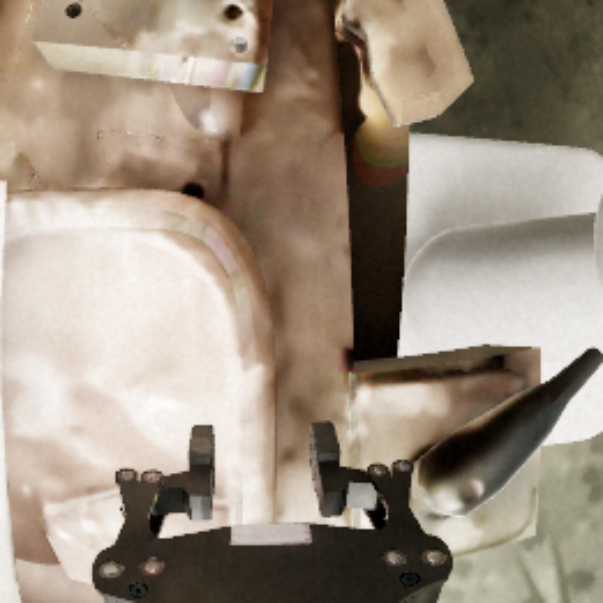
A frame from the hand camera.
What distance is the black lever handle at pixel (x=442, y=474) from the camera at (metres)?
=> 0.22 metres
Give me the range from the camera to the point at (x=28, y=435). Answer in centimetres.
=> 23 centimetres
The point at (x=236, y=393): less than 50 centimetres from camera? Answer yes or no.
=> yes
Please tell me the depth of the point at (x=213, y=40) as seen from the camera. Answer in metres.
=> 0.23 metres
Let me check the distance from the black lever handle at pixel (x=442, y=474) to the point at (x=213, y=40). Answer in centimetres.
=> 21 centimetres
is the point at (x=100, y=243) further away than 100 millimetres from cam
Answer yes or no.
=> yes
